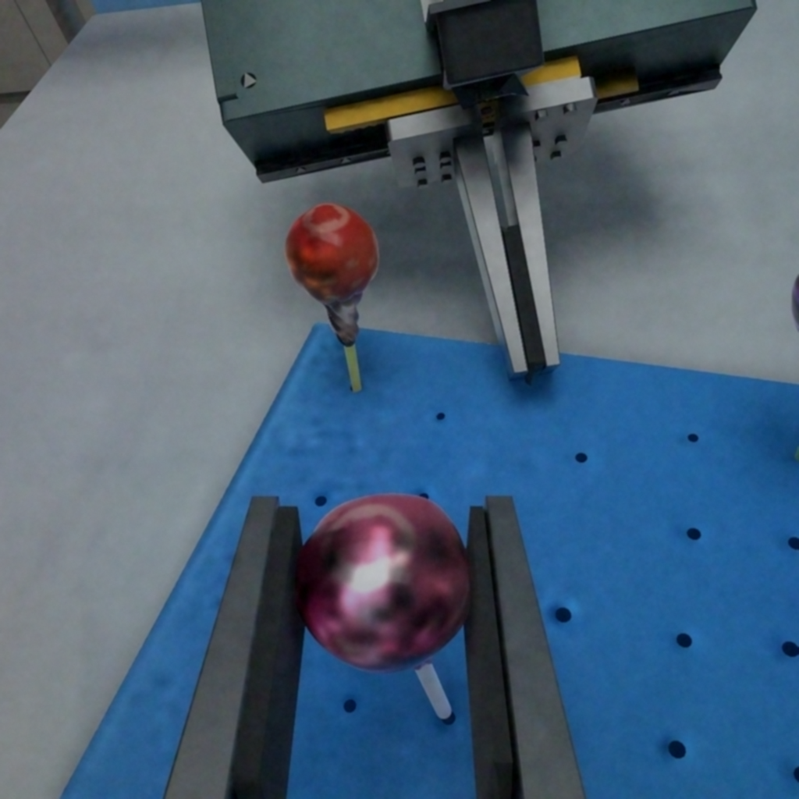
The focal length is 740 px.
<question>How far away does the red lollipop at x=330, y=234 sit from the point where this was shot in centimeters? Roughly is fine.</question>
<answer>around 19 cm</answer>
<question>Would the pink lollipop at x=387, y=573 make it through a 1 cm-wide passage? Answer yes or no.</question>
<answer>no</answer>
